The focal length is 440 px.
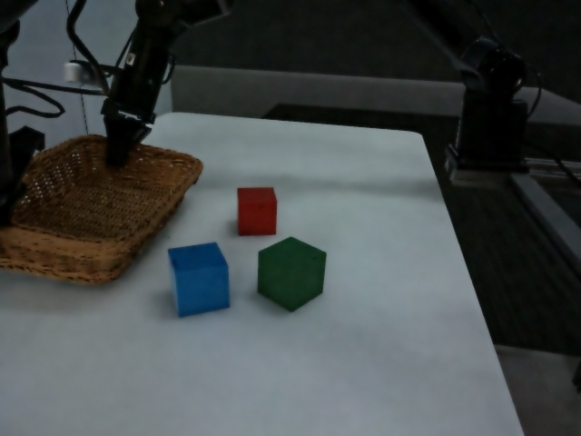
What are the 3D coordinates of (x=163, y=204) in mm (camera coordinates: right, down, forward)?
(-146, -15, 504)

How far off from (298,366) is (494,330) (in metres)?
1.46

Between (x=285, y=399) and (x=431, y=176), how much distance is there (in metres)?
0.60

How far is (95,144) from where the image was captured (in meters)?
0.65

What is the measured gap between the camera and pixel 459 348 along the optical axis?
1.291ft

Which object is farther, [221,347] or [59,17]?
[59,17]

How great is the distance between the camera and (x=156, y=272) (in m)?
0.49

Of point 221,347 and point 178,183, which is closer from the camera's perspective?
point 221,347

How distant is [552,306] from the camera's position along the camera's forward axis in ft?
5.72

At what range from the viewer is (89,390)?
0.33 m

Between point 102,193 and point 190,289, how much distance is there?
28.3cm

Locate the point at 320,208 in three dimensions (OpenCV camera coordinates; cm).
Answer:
(4.5, -1.5, 66.6)

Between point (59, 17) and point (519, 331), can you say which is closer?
point (59, 17)

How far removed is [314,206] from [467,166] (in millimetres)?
248

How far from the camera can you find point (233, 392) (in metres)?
0.34

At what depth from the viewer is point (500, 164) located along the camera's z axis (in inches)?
26.53

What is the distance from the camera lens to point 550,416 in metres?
0.65
